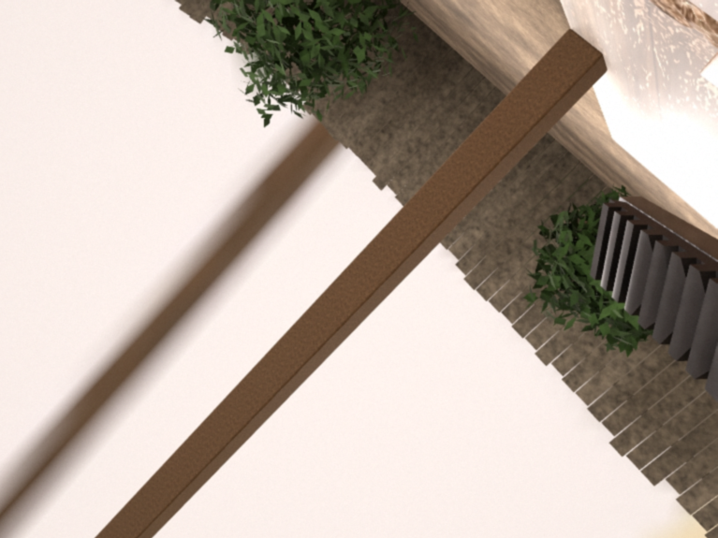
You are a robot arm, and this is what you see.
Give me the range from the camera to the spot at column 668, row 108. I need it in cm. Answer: ~91.3cm
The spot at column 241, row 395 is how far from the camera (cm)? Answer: ~119.2cm
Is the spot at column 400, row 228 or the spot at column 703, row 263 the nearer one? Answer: The spot at column 703, row 263
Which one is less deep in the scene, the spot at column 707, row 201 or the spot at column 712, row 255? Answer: The spot at column 712, row 255
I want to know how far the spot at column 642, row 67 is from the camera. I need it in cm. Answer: ~84.8cm
